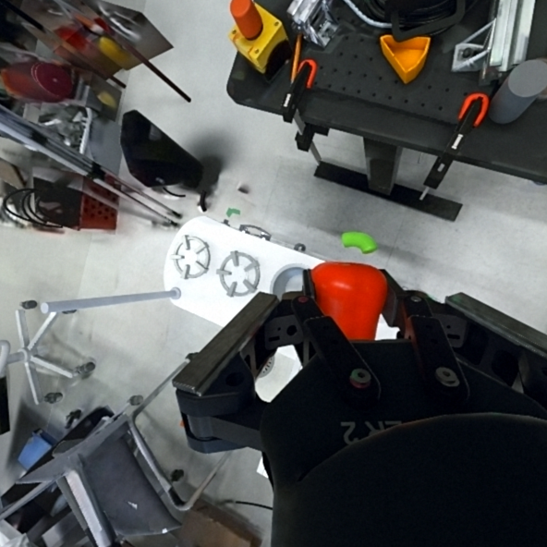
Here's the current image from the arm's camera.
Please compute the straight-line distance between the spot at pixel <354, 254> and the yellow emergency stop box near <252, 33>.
85.1 cm
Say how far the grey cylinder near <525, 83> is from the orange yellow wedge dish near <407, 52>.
17.2 cm
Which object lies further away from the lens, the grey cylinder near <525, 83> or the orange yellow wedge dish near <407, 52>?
the orange yellow wedge dish
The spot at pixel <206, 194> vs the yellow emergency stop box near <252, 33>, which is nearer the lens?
the yellow emergency stop box near <252, 33>
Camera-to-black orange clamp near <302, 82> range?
43.0 cm
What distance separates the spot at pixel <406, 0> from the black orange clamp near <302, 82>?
17.1 cm
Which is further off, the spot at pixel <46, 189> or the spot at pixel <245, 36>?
the spot at pixel <46, 189>
